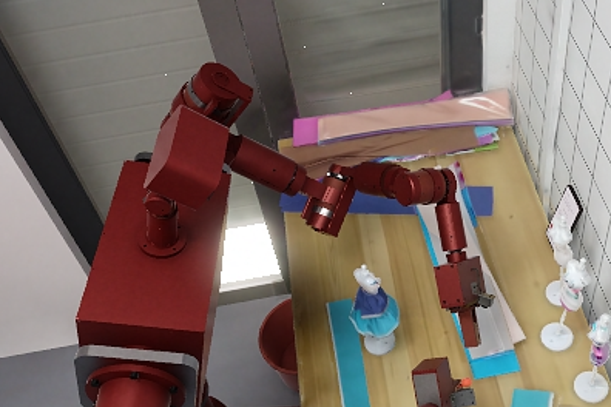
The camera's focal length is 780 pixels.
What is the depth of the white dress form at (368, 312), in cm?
149.5
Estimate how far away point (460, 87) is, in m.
2.06
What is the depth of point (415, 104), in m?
2.04
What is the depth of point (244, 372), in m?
2.42
